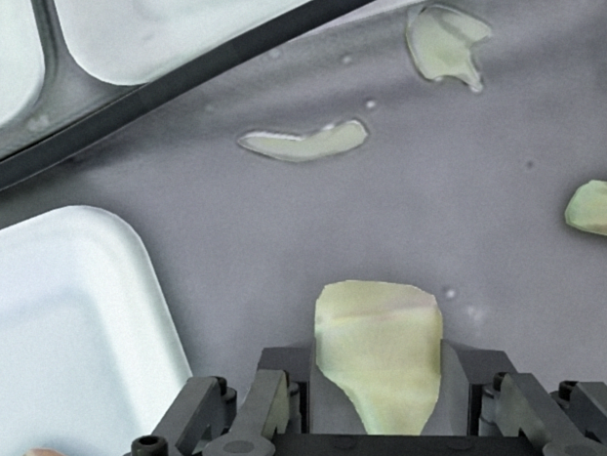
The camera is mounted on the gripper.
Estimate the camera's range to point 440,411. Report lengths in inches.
10.7 in.
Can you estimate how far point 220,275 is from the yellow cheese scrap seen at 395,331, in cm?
7.9 cm.
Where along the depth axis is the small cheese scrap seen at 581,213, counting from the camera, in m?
0.272 m.
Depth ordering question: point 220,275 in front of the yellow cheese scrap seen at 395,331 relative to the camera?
No.
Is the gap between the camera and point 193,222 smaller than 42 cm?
Yes.
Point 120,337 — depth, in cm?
27.2 cm.
